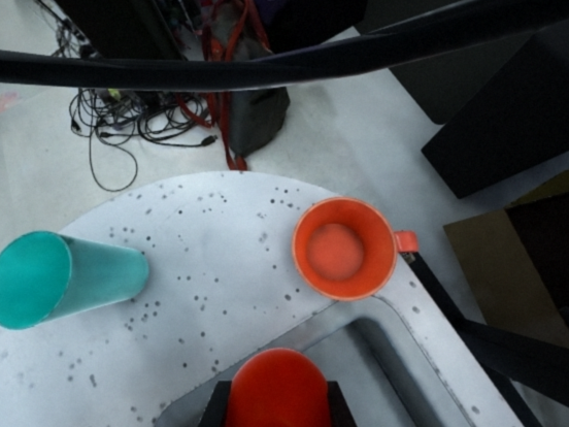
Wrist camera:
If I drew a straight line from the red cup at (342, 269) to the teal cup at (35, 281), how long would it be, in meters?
about 0.192m
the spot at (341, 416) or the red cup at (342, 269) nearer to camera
the spot at (341, 416)
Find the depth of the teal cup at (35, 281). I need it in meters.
about 0.135m
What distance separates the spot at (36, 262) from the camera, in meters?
about 0.135m
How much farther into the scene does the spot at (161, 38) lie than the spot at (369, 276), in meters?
about 0.559m
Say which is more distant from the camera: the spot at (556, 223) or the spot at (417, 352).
the spot at (556, 223)
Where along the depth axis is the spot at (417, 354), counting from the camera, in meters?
about 0.150m
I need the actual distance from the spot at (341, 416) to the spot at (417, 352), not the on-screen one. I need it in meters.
about 0.099m
